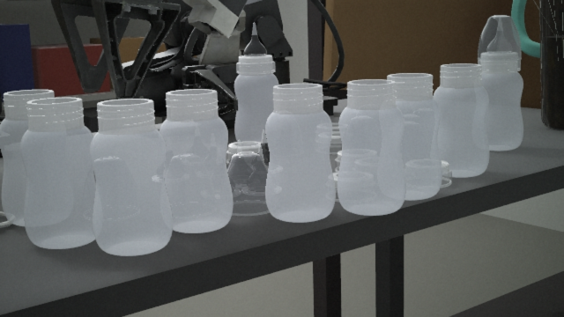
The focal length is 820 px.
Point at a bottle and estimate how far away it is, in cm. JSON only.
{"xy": [129, 173], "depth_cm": 52.8}
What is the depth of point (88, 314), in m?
0.492
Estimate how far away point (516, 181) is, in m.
0.752
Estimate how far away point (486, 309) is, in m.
1.982
